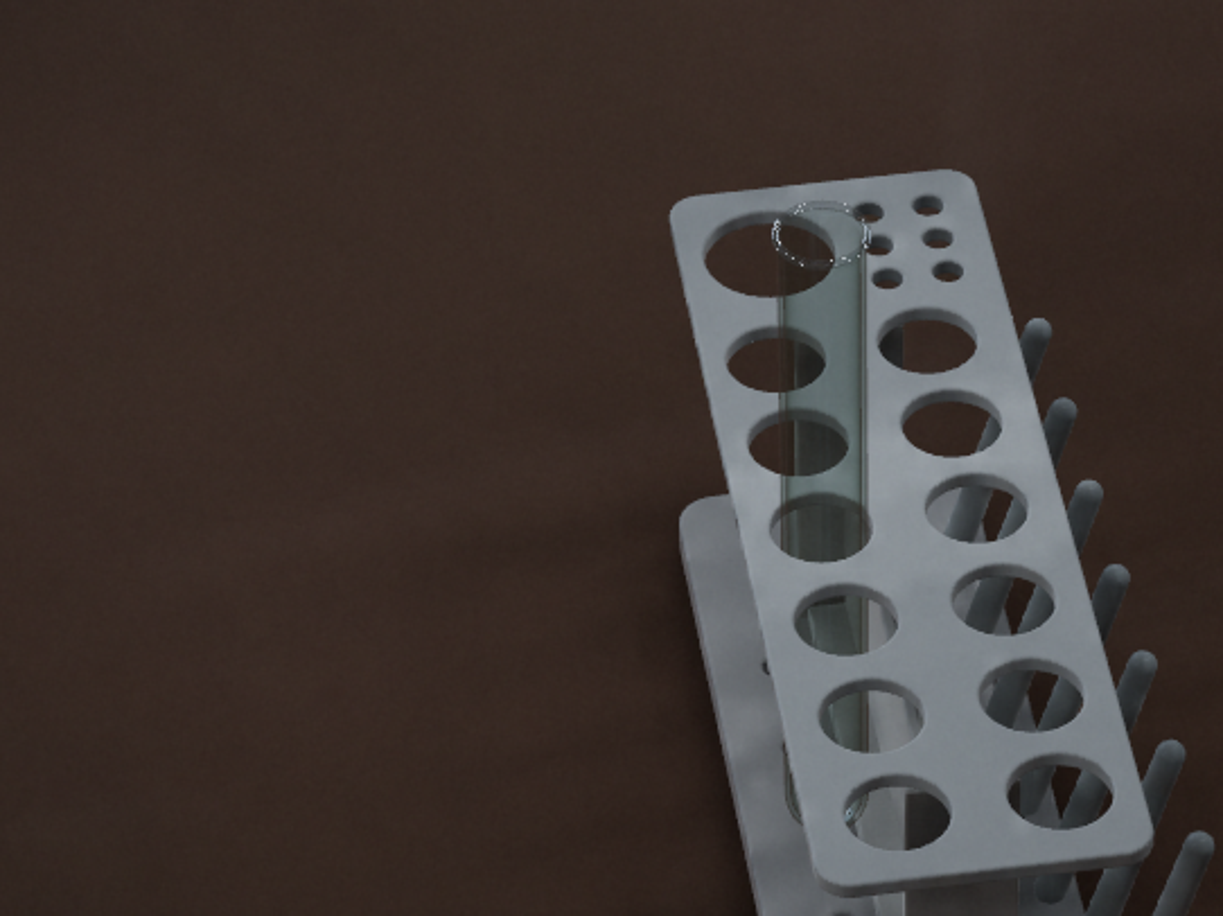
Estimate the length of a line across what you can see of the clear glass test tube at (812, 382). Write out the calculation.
Real span ≈ 1.8 cm
Endpoints: (778, 382), (866, 382)
Span in pixels = 866 - 778 = 88 px
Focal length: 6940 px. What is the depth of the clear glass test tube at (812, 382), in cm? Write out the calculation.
Depth = focal length × real span / span in pixels = 6940 × 1.8 / 88 = 142.0 cm
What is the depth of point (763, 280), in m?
1.680
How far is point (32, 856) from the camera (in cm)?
153.8
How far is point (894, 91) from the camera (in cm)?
173.4
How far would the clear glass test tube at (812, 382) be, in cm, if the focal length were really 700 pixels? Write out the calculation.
Depth = focal length × real span / span in pixels = 700 × 1.8 / 88 = 14.3 cm
